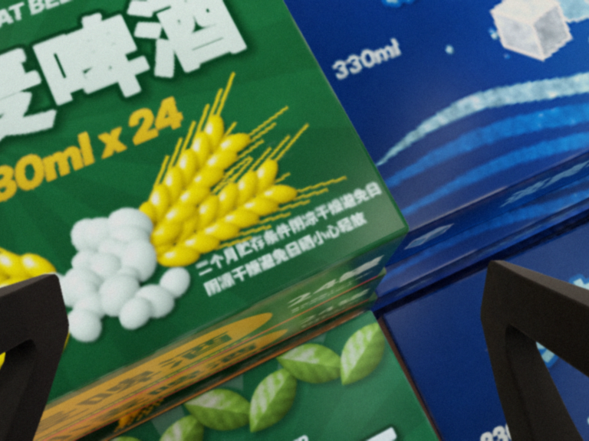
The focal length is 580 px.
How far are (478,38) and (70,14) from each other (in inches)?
12.18

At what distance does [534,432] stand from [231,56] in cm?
26.0

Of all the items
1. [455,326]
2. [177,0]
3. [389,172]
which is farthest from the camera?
[455,326]

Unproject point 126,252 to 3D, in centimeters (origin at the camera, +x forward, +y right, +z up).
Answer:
(28.3, -8.1, -1.5)

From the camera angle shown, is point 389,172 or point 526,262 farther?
point 526,262

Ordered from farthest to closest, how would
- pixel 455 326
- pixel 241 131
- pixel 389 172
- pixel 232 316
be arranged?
1. pixel 455 326
2. pixel 389 172
3. pixel 241 131
4. pixel 232 316

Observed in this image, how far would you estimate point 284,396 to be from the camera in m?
0.488

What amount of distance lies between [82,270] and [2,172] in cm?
6.6

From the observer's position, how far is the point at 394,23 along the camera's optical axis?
472 millimetres

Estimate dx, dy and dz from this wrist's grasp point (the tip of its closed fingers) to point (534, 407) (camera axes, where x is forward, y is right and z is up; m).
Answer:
(-0.023, 0.046, -0.017)

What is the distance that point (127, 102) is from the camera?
0.305 m

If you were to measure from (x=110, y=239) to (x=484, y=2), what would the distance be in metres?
0.364

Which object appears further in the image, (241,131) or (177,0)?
(177,0)

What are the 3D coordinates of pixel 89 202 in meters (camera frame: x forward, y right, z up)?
(0.290, -0.101, 0.009)

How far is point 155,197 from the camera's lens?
0.291 m

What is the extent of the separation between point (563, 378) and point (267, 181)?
0.354 metres

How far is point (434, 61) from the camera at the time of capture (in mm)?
462

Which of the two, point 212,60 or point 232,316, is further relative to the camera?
point 212,60

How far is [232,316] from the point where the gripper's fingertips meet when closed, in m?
0.161

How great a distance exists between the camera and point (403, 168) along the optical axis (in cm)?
43.7

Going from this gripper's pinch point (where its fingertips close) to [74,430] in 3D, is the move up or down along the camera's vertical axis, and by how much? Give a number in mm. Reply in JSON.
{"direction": "down", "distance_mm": 135}

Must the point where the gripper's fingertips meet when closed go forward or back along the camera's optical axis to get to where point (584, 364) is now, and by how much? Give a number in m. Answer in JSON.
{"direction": "back", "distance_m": 0.043}

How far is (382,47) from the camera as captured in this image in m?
0.466

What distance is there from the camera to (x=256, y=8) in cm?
32.2

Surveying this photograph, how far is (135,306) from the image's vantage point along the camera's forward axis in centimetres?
27.6

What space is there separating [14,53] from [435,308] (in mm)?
378

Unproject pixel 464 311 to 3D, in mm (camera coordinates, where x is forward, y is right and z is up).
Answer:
(513, 150, -81)
